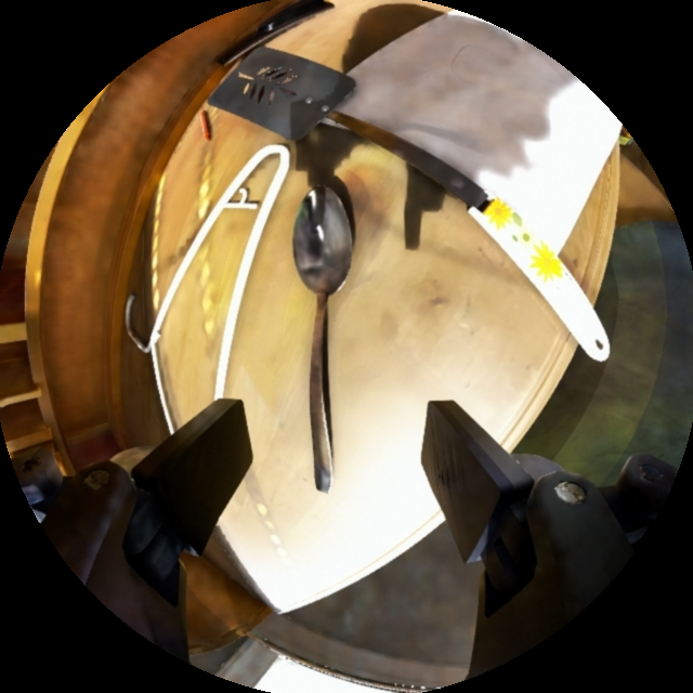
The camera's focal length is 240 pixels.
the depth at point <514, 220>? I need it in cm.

I'd estimate 9.7 centimetres.

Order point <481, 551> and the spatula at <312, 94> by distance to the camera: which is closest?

Point <481, 551> is nearer.

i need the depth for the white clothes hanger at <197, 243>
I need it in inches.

Depth: 7.1 inches.

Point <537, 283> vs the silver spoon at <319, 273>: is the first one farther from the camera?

Nope

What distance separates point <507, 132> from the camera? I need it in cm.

I'd estimate 9.1 centimetres.

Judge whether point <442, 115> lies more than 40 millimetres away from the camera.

Yep

